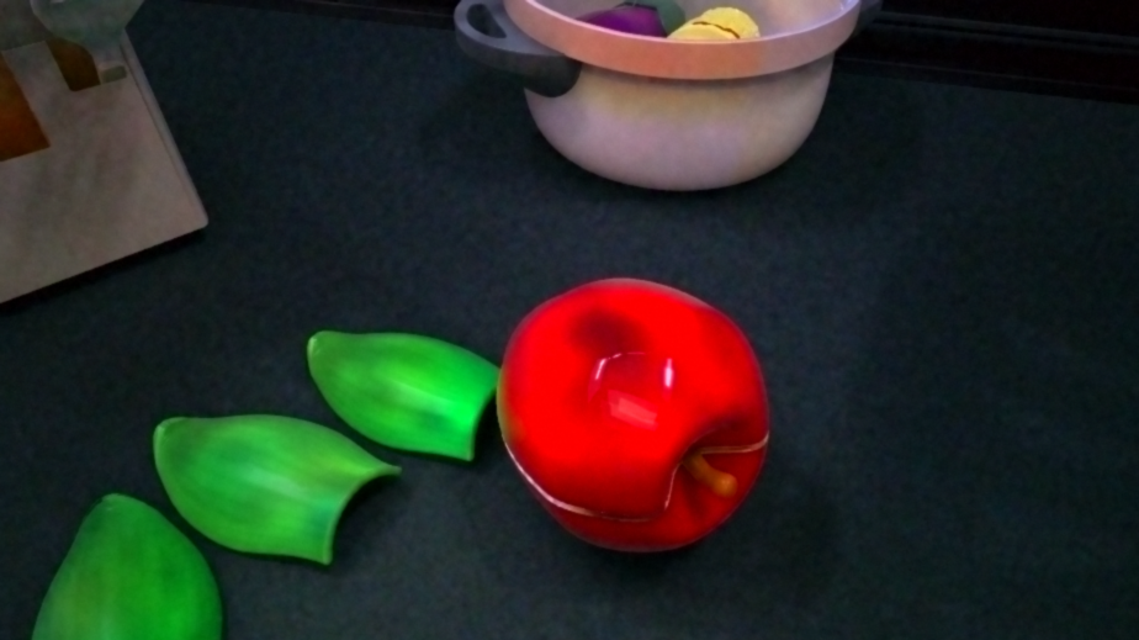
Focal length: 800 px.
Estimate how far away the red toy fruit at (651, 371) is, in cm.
15.3
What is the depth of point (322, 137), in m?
0.287
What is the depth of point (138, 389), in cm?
20.3
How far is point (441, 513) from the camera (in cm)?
18.1
